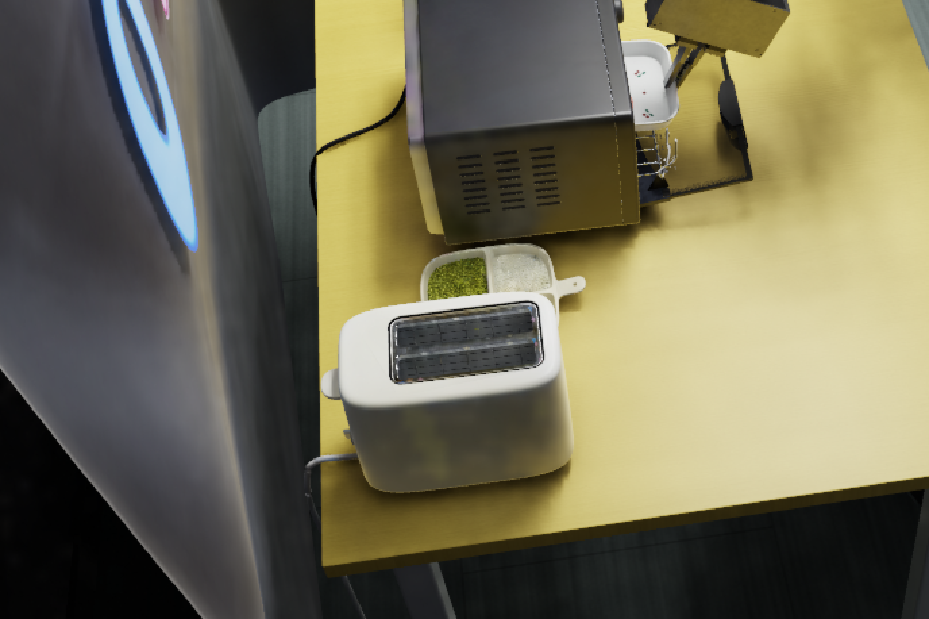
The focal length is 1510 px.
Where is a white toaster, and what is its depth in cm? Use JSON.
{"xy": [435, 400], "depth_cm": 146.2}
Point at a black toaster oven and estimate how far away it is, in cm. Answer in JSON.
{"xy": [501, 35], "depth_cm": 173.0}
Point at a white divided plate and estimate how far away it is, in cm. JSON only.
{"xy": [579, 284], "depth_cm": 172.2}
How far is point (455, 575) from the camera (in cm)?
238.2
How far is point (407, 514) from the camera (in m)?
1.579
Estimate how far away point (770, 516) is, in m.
2.409
